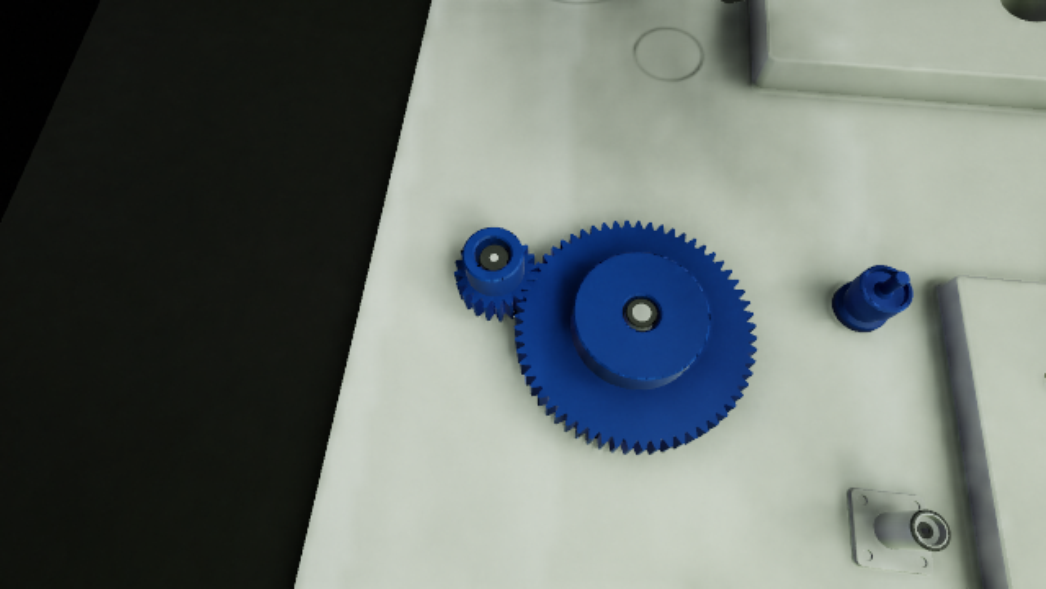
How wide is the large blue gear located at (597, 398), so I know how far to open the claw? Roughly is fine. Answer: 0.06m
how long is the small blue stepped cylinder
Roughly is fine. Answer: 0.02m
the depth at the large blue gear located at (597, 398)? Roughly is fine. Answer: 0.15m
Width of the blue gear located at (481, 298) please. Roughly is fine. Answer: 0.02m
